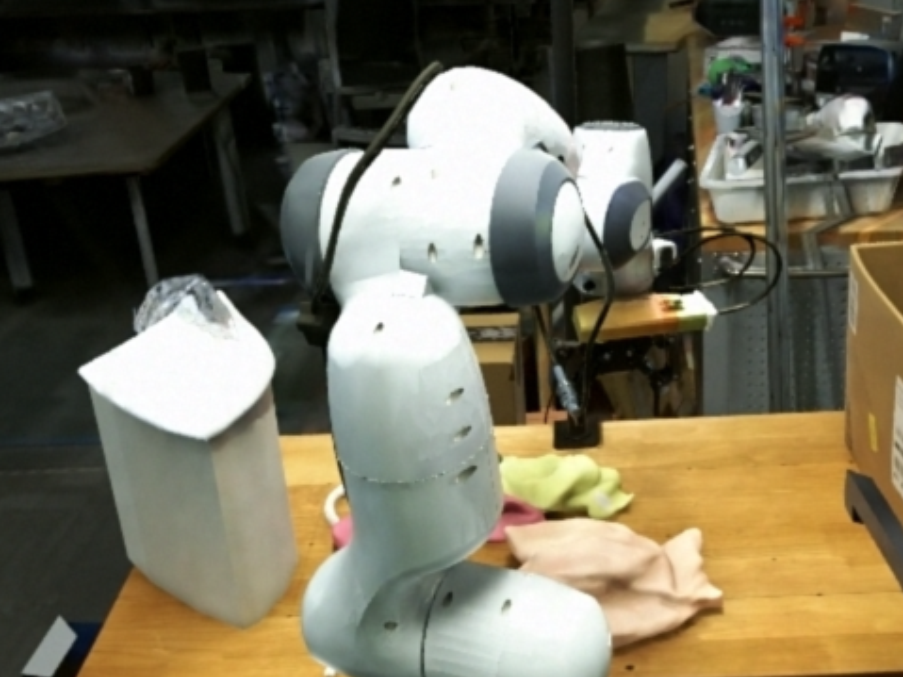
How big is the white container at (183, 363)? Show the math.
Real span ≈ 45.6 cm
Edge pixels: (156, 286), (246, 629)
Span in pixels = √((246 - 156)² + (629 - 286)²) = 355 px
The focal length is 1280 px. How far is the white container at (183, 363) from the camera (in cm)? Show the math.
Depth = focal length · real span / span in pixels = 1280 · 45.6 / 355 = 164.4 cm
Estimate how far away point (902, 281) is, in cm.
176.3
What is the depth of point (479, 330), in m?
2.452
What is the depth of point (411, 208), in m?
0.848
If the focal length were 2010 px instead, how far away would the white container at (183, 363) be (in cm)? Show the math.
Depth = focal length · real span / span in pixels = 2010 · 45.6 / 355 = 258.2 cm
